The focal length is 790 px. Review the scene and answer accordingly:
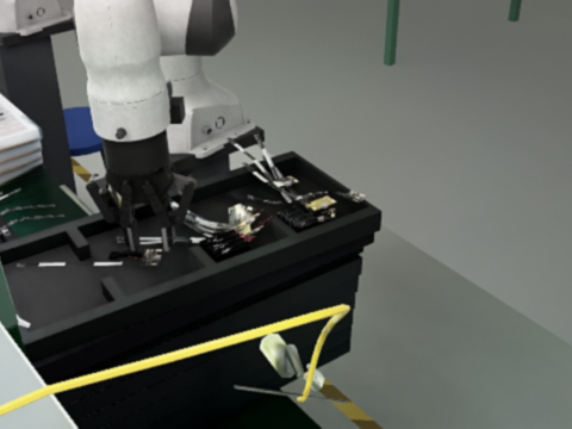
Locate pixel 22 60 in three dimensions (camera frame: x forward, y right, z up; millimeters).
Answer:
(2015, -682, 399)

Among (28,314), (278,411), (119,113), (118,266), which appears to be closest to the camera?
(119,113)

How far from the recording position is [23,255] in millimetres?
1016

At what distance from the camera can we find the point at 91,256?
1.013 meters

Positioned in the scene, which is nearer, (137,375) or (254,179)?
(137,375)

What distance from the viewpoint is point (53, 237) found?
1.027m

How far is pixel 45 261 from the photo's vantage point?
3.317ft

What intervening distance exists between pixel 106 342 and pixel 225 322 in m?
0.175

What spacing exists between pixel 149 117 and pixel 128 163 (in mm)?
64

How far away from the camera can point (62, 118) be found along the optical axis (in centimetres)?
216.0

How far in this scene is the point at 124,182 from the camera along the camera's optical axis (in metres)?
0.930

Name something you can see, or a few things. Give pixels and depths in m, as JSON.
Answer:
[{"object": "black container", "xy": [176, 400], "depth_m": 1.021}, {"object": "white tray", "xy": [20, 124], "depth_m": 1.638}, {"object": "yellow hose", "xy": [322, 340], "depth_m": 0.656}]

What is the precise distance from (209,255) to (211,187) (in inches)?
6.66

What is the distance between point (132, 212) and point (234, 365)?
0.249 meters

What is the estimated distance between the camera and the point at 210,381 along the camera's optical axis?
3.419ft

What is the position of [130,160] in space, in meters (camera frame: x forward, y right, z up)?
(0.888, -0.176, 0.061)

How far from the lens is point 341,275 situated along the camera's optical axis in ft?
3.609

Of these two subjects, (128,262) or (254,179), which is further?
(254,179)
